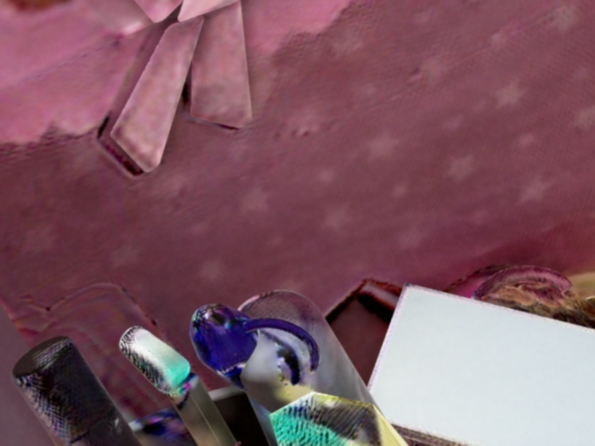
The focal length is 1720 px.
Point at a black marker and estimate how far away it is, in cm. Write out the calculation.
Location: (89, 417)
Opposite edges: (42, 425), (103, 385)
Size in the image = √((103 − 42)² + (425 − 385)²) = 73 px
Actual size ≈ 1.4 cm
Depth = focal length × actual size ÷ size in the image = 1720 × 1.4 ÷ 73 = 33.0 cm
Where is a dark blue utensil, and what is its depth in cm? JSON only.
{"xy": [226, 343], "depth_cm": 35.4}
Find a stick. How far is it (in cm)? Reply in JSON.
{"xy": [204, 429], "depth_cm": 37.7}
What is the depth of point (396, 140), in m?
0.43
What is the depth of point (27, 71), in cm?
39.3
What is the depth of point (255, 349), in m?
0.36
